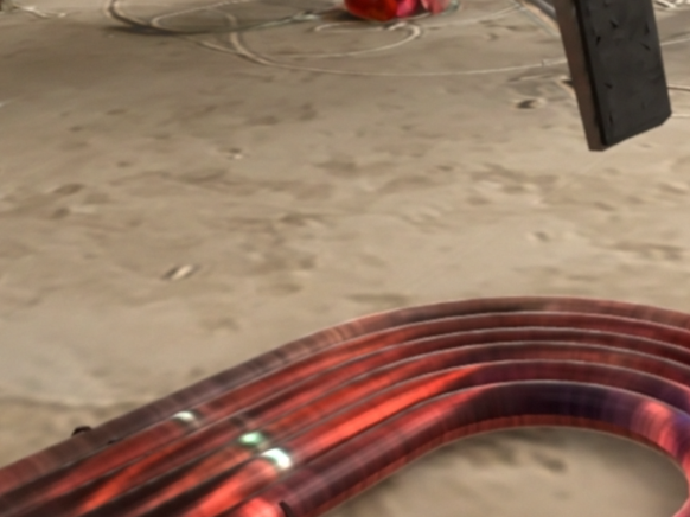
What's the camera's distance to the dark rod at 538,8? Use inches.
42.3 inches

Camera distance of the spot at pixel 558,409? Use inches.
16.1 inches

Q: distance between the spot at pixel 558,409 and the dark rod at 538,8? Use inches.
28.1 inches

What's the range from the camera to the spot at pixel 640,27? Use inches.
12.5 inches

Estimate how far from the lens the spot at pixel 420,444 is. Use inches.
15.7 inches

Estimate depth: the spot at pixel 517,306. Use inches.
19.0 inches

